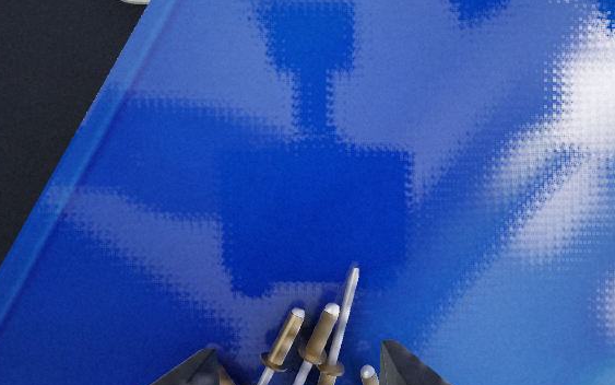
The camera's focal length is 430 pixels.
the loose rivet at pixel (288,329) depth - 105 mm
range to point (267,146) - 100 mm
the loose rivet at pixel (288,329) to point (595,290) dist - 78 mm
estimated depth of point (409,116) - 97 mm
